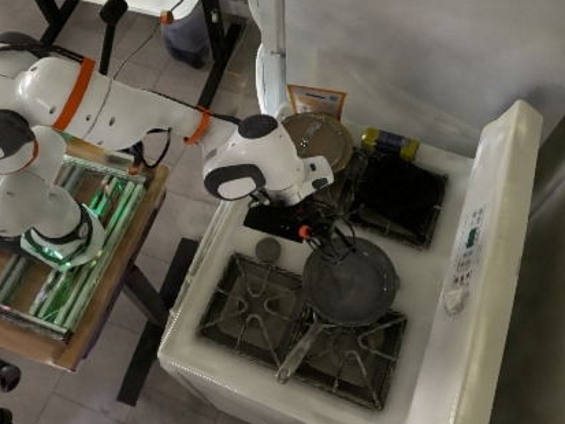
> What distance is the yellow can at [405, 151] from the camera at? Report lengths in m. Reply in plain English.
It's about 1.35 metres away.
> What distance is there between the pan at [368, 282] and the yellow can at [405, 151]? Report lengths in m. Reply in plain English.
I get 0.36 metres.
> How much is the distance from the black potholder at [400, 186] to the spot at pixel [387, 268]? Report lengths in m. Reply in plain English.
Best guess: 0.23 metres.
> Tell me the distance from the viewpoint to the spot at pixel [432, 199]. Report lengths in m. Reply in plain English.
About 1.30 metres from the camera.
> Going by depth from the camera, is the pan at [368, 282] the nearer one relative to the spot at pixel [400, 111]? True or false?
true
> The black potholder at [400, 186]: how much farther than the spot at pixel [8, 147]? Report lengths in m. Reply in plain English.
The black potholder at [400, 186] is 0.50 metres farther back.
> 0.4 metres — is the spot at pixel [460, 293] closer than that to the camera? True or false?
false
